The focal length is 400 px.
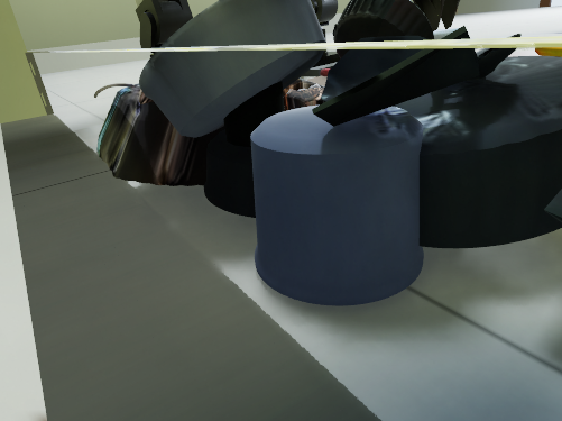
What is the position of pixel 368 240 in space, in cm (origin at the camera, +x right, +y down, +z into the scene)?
(4.0, 1.4, 18.1)

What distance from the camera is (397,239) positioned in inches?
7.39

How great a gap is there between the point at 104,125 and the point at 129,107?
2.9 cm

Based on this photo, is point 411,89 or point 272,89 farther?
point 272,89

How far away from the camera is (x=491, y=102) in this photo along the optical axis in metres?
0.201

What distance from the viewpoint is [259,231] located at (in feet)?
0.690

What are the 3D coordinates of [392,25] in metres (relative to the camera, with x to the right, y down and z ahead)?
(0.126, -0.209, 0.464)

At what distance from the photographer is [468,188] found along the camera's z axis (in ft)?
0.607

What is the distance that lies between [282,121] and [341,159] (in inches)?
1.99

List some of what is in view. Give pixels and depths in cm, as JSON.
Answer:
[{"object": "blue-gray cylinder", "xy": [357, 176], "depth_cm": 16.9}]

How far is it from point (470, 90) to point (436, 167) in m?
0.067

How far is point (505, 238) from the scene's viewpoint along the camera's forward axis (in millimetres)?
194

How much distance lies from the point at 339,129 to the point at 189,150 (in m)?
0.157

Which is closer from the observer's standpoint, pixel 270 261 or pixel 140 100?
pixel 270 261

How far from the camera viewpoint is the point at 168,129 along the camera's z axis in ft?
1.006

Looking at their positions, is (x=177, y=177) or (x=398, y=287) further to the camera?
(x=177, y=177)

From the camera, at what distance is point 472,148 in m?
0.177

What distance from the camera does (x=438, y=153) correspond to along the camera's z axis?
18.2cm
